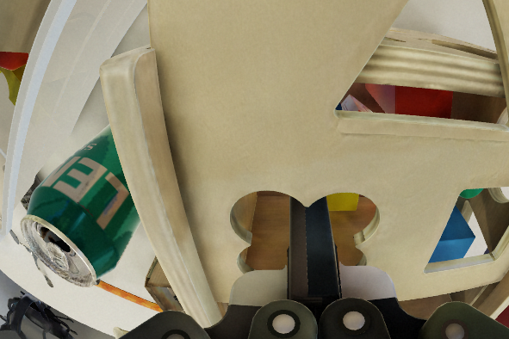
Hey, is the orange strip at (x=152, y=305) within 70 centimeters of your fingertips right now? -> yep
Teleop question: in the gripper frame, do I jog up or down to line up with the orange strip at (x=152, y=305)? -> down
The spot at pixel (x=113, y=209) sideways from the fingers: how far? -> left: 10.0 centimeters
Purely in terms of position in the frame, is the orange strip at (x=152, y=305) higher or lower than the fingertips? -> lower
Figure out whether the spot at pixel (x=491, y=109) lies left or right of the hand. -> right
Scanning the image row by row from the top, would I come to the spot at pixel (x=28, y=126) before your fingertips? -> yep
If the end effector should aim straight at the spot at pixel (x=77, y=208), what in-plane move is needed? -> left: 11.0 centimeters and down: 1.5 centimeters
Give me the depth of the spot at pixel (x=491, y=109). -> 10.7 centimeters
